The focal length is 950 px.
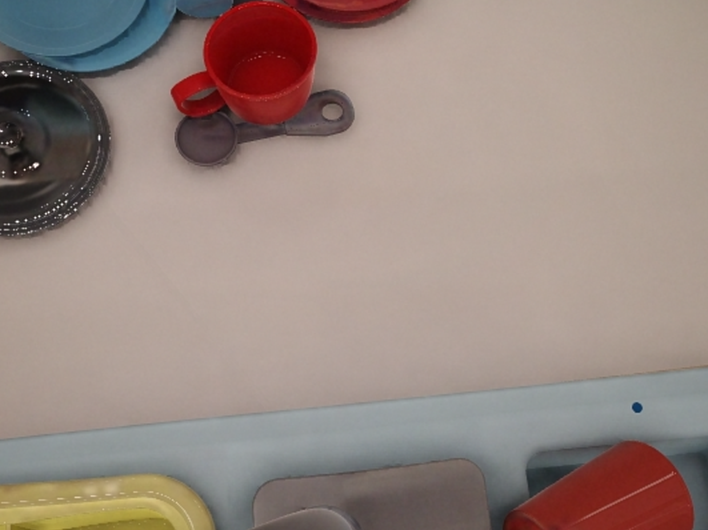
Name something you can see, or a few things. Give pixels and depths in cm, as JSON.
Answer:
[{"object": "red plate", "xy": [388, 8], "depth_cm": 51.3}, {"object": "red mug", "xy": [272, 55], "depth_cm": 50.7}, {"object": "silver pot lid", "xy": [26, 168], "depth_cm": 47.4}, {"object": "grey utensil", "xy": [219, 132], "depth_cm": 49.4}]

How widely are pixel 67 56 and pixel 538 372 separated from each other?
11.47 inches

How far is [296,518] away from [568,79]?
371 mm

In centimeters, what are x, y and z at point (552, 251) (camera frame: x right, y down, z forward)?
(10.2, -0.7, 48.9)

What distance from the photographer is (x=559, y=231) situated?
1.616 feet

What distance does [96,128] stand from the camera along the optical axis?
0.483 metres

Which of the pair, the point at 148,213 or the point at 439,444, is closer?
the point at 439,444

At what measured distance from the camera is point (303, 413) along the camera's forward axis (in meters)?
0.364

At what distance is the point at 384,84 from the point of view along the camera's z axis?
1.675 feet

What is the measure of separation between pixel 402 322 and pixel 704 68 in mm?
224

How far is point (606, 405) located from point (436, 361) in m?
0.116

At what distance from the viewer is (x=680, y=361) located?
1.563 feet

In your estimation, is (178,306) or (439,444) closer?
(439,444)

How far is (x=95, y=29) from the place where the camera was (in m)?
0.500

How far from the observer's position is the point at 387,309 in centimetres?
47.5

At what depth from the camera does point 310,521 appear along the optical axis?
0.686ft

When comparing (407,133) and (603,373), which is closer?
(603,373)

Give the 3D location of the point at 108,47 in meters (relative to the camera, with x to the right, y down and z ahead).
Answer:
(-0.130, -0.115, 0.501)
